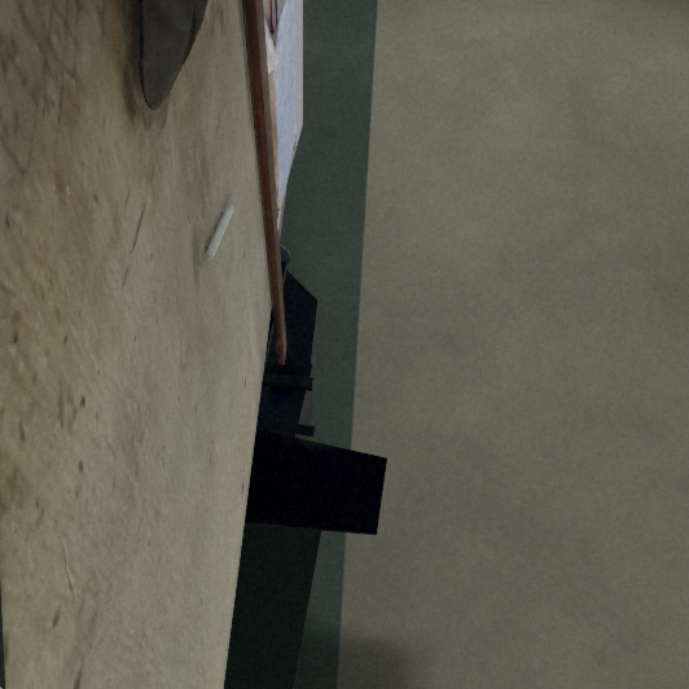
Which sits further from the lens, the point at (12, 70) or the point at (218, 294)?
=> The point at (218, 294).
What depth would a depth sensor at the camera report for the long brown bar near (259, 79) (inches)? No need to be exact.
=> 35 inches.
Depth of the point at (100, 266) from the viewer (inches)? No need to be exact.
=> 16 inches.
how far the point at (170, 183) from the long brown bar near (259, 79)
Give it in inches. No need to be exact.
=> 15 inches.
